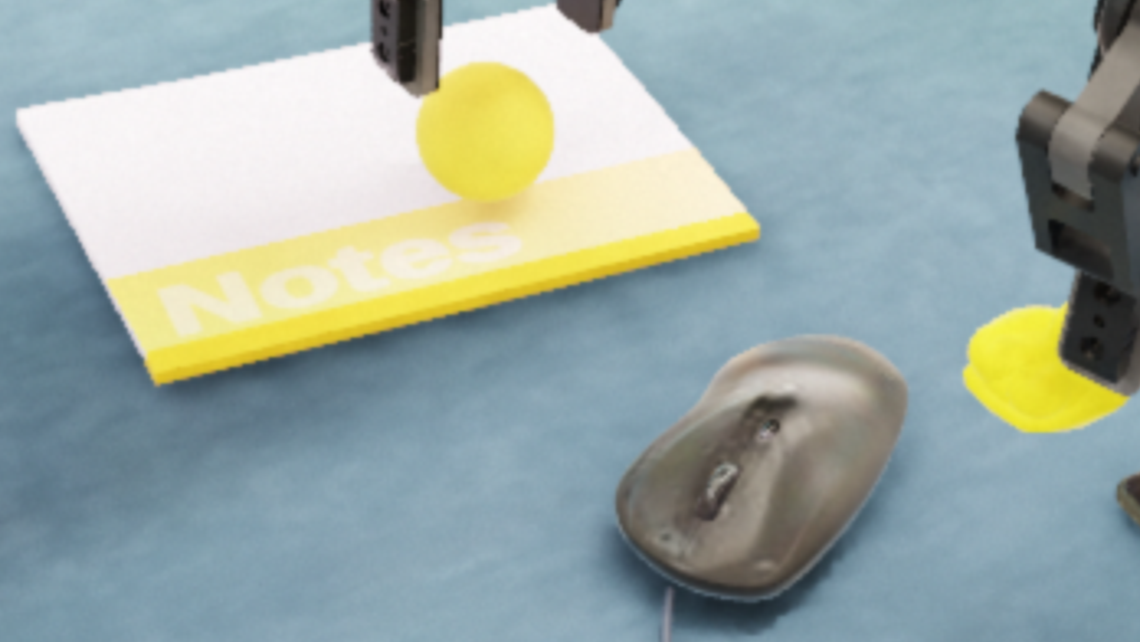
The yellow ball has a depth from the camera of 78.8 cm.
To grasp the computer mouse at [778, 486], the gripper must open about 5.5 cm.
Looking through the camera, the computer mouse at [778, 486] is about 68.3 cm away.
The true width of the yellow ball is 4.5 cm.
